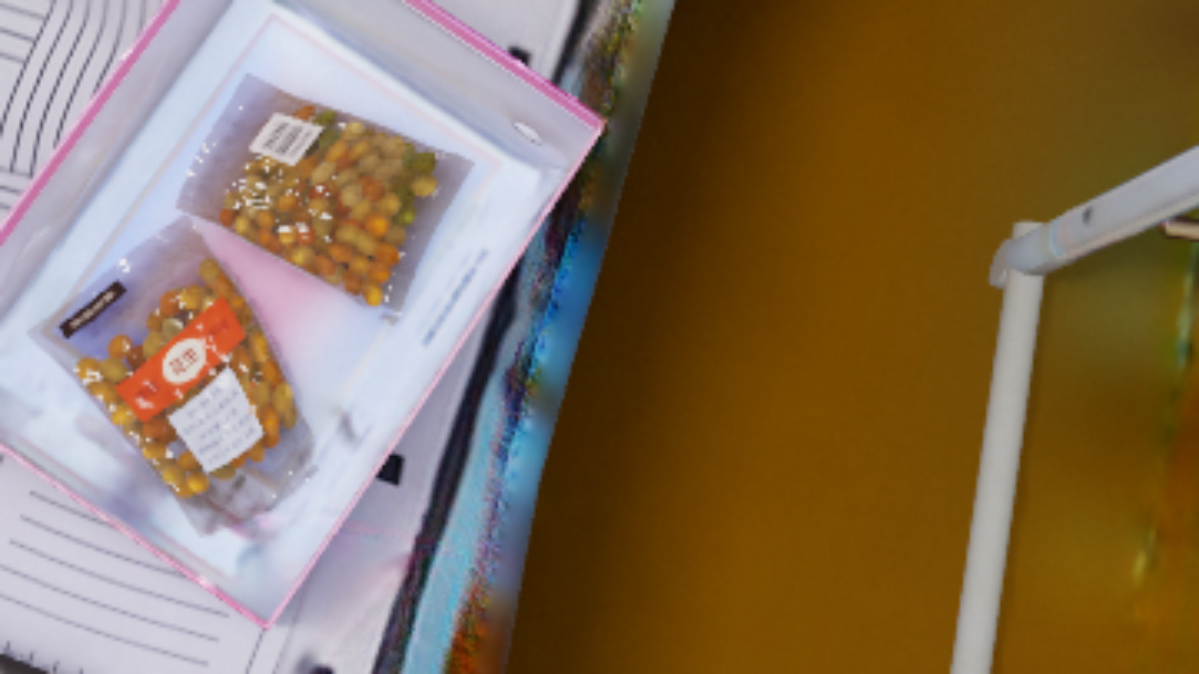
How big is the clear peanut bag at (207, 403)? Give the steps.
Real size: about 14.7 cm
Opposite edges: (106, 272), (283, 501)
Size in the image = sqrt((283 - 106)^2 + (501 - 272)^2) = 289 px
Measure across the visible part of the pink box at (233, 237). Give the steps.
Real size: about 22.8 cm
Opposite edges: (70, 126), (440, 378)
Size in the image = sqrt((440 - 70)^2 + (378 - 126)^2) = 448 px
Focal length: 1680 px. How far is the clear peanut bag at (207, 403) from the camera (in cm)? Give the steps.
Depth = focal length * real size / size in the image = 1680 * 14.7 / 289 = 85.5 cm
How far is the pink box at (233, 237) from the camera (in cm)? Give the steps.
Depth = focal length * real size / size in the image = 1680 * 22.8 / 448 = 85.5 cm
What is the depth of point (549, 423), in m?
0.891
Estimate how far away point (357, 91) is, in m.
0.885
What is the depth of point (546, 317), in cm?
88.2
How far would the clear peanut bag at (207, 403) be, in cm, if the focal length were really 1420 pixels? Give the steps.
Depth = focal length * real size / size in the image = 1420 * 14.7 / 289 = 72.2 cm
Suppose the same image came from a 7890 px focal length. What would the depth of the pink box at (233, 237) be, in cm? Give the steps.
Depth = focal length * real size / size in the image = 7890 * 22.8 / 448 = 401.5 cm
